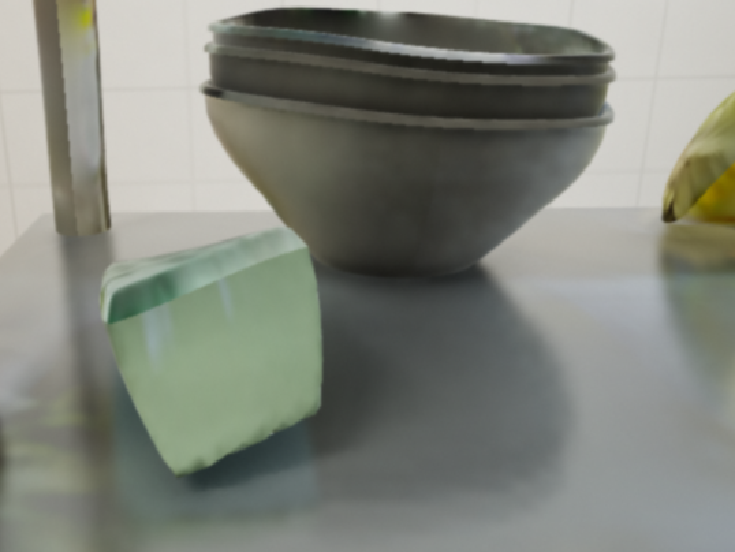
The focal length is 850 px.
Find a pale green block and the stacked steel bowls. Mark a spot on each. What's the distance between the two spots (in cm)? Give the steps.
Pale green block: at (213, 381), depth ~ 21.5 cm
Stacked steel bowls: at (362, 127), depth ~ 30.1 cm
Gap across the image ~ 9.5 cm
Depth gap = 30.1 - 21.5 = 8.6 cm
Distance = sqrt(gap across the image**2 + depth gap**2) = sqrt(9.5**2 + 8.6**2) = 12.8 cm
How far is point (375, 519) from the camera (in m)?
0.199
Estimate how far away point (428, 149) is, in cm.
30.0
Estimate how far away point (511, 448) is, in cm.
22.8
